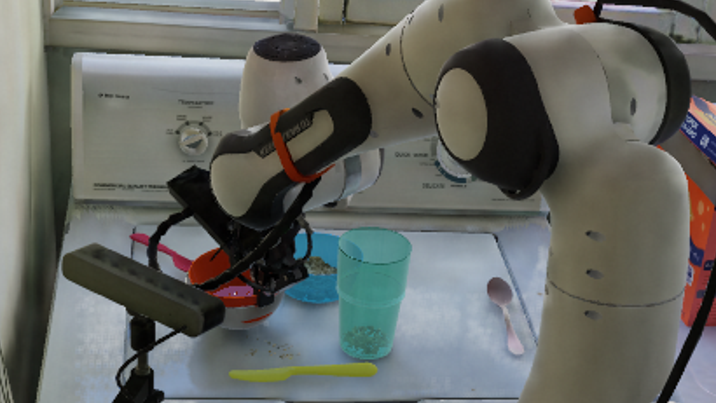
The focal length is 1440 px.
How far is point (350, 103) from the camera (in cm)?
124.9
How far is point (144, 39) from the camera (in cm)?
218.0
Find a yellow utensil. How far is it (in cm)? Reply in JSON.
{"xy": [283, 374], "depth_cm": 168.2}
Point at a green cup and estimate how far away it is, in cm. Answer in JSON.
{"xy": [372, 302], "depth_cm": 167.5}
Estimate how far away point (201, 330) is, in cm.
136.9
